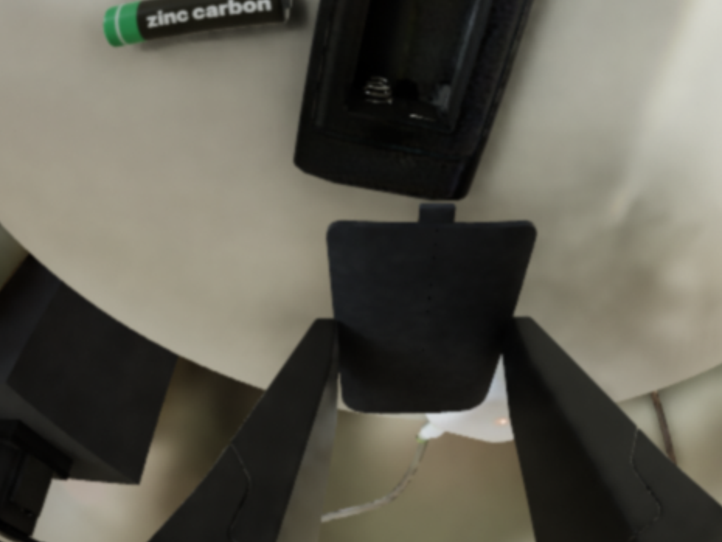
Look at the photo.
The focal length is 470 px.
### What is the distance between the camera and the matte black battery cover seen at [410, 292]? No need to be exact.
0.08 meters

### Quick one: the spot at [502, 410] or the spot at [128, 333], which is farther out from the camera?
the spot at [128, 333]

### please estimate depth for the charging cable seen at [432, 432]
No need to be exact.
0.21 meters

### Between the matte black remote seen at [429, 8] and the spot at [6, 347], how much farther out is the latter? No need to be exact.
0.17 meters

